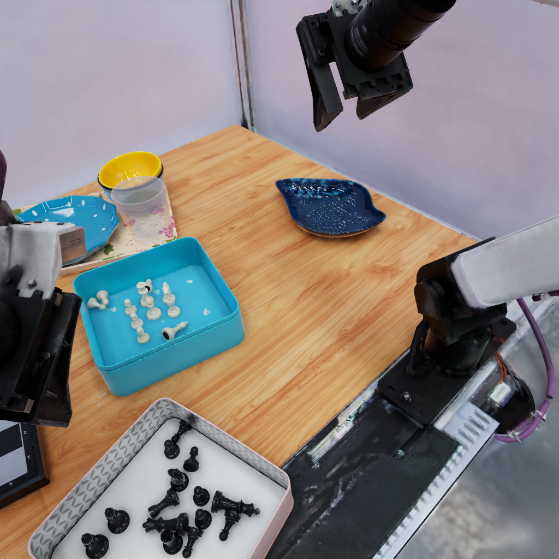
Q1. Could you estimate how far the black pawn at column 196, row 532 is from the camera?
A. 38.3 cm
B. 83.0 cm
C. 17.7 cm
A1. A

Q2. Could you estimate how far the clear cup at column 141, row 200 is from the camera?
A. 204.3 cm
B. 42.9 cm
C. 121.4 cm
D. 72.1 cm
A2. D

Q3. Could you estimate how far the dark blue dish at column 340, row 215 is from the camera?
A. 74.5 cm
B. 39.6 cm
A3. A

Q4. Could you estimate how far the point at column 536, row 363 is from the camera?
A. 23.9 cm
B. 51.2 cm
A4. B

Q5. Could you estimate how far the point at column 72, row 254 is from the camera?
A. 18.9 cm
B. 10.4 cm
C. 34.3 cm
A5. C

